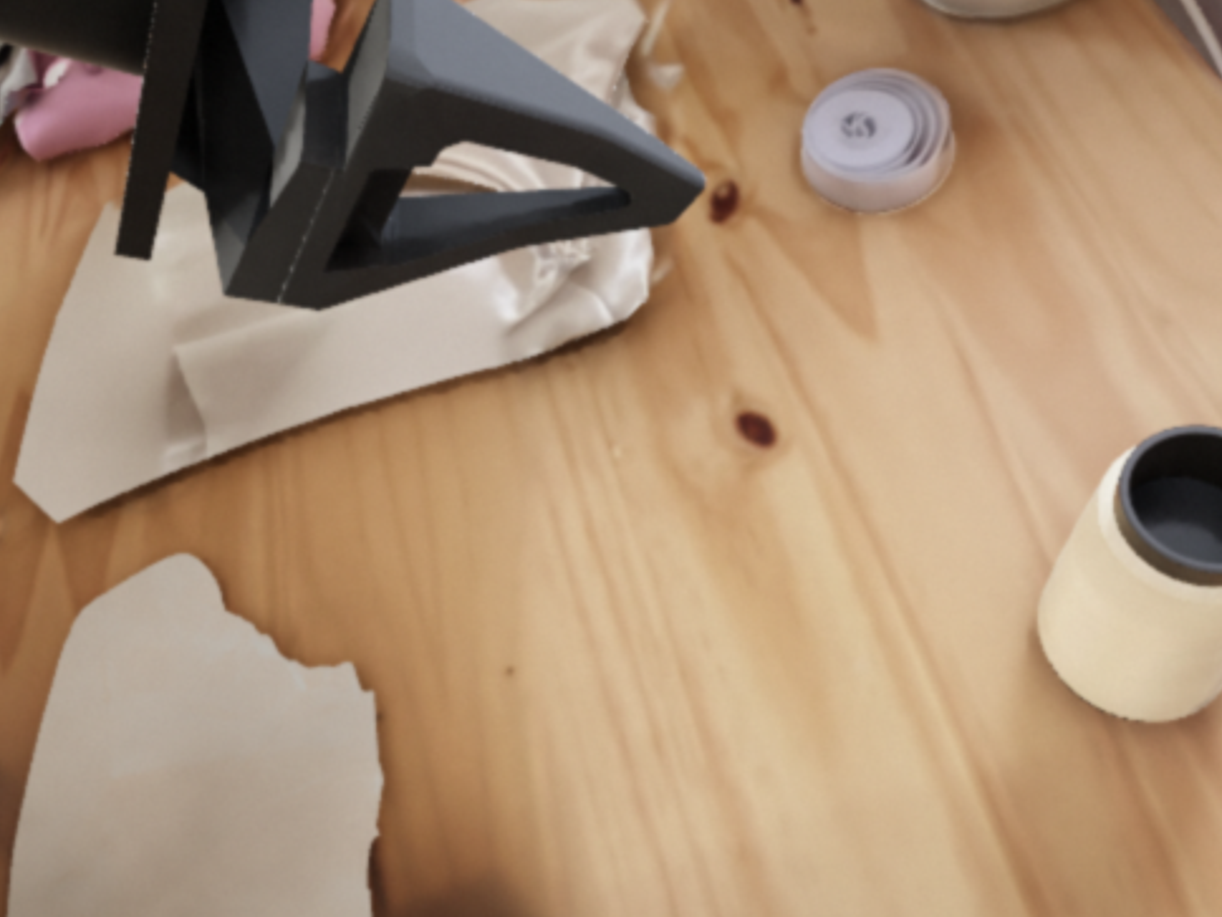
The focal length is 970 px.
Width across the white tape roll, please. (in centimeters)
Roughly 5.9 cm.
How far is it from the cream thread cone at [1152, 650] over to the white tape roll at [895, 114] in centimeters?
Roughly 23.2 cm.
